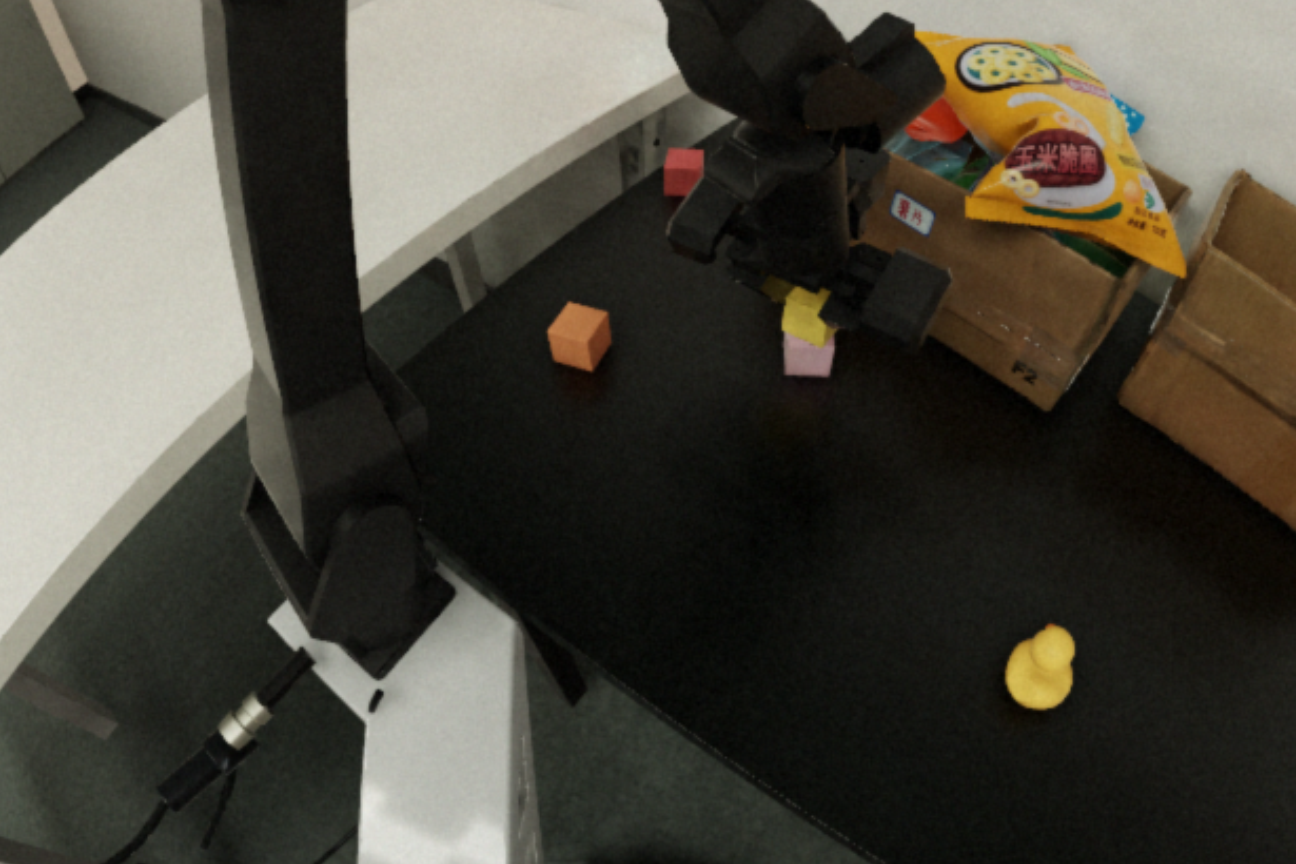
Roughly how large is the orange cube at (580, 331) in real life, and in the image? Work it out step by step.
Real span ≈ 4.7 cm
Opposite edges: (571, 366), (587, 307)
Span in the image = sqrt((587 - 571)^2 + (366 - 307)^2) = 61 px
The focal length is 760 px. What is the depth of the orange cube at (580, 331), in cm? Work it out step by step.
Distance = focal length * real span / span in the image = 760 * 4.7 / 61 = 58.6 cm
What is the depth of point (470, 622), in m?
0.37
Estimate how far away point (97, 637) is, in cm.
113.5
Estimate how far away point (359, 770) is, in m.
1.07
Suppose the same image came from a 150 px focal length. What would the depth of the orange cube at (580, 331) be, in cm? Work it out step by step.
Distance = focal length * real span / span in the image = 150 * 4.7 / 61 = 11.6 cm
